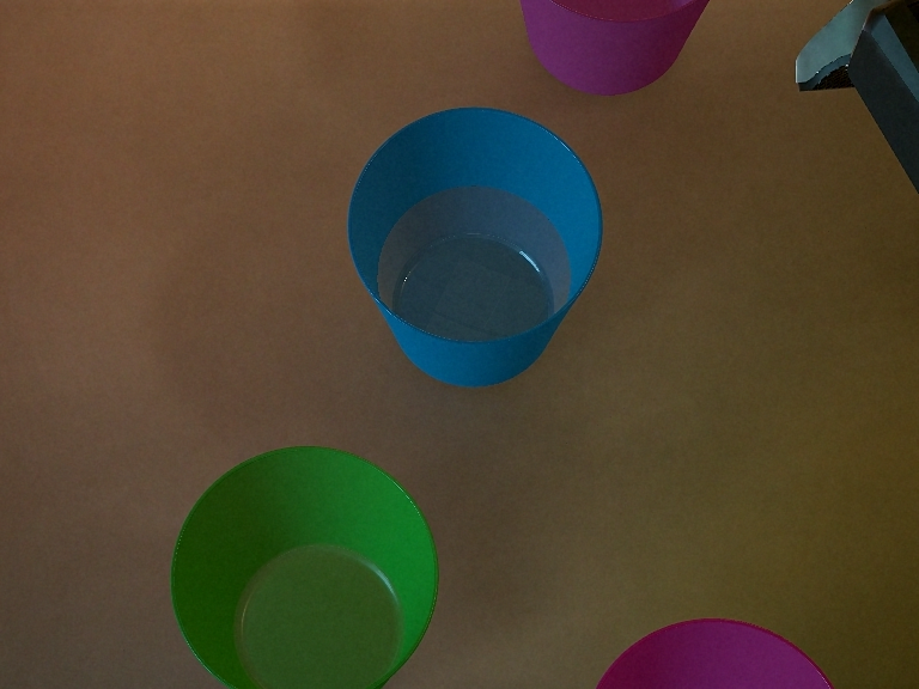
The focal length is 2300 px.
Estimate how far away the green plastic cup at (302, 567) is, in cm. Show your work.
True size ≈ 8.0 cm
Edges: (171, 567), (439, 567)
Size in the image = 439 - 171 = 268 px
Depth = focal length × true size / size in the image = 2300 × 8.0 / 268 = 68.7 cm
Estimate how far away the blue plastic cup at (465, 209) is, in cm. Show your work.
True size ≈ 8.2 cm
Edges: (414, 121), (545, 346)
Size in the image = √((545 - 414)² + (346 - 121)²) = 260 px
Depth = focal length × true size / size in the image = 2300 × 8.2 / 260 = 72.5 cm
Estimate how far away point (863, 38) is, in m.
0.483
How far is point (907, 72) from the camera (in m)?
0.473
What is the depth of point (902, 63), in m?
0.474
